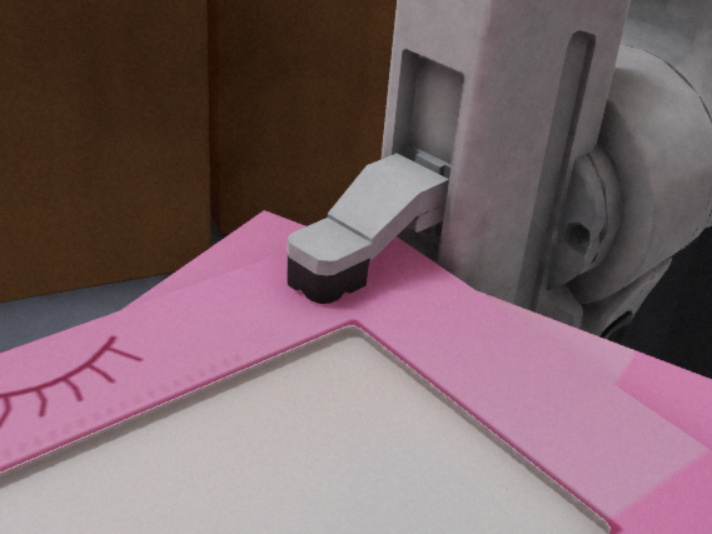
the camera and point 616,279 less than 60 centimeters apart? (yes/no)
yes
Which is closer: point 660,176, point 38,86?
That would be point 660,176.
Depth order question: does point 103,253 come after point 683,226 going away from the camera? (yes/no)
yes
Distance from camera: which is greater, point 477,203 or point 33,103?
Point 33,103 is more distant.
